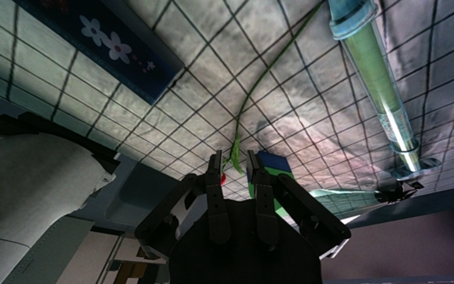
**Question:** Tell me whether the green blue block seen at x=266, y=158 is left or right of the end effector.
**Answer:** Right

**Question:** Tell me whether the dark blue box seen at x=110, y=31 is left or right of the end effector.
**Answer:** Left

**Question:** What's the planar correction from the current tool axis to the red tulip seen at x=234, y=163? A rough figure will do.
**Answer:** Right: 0.01 metres, then down: 0.07 metres

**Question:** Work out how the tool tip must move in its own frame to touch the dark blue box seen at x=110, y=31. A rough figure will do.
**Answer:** Left: 0.11 metres, then up: 0.12 metres, then forward: 0.01 metres

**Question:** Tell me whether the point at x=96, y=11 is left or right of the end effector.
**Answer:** Left

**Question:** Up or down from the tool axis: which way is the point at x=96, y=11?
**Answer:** Up

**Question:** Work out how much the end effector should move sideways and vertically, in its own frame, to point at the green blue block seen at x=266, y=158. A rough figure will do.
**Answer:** Right: 0.06 metres, then down: 0.05 metres

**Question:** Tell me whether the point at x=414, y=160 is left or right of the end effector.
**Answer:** Right

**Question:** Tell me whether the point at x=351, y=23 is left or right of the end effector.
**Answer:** Right

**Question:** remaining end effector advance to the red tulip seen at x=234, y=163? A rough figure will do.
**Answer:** 0.07 metres

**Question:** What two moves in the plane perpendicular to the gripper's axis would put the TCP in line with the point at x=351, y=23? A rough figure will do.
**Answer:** Right: 0.10 metres, then up: 0.13 metres

